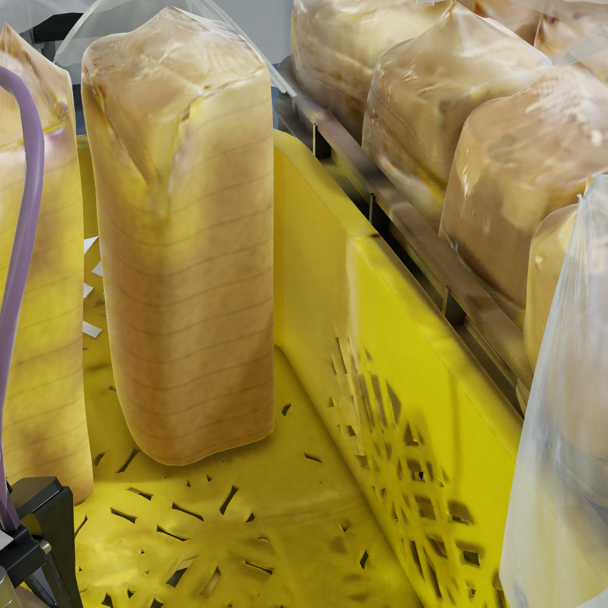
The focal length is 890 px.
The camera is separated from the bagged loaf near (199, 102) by 0.42 metres.
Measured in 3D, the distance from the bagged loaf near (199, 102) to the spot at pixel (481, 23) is 0.17 metres.
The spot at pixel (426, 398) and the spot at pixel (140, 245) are 0.16 metres apart.
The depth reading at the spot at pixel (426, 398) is 0.42 metres.
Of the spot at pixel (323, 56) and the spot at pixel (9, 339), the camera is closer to the spot at pixel (9, 339).
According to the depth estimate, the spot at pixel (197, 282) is 0.47 metres from the camera.
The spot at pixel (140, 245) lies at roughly 0.45 metres from the camera.
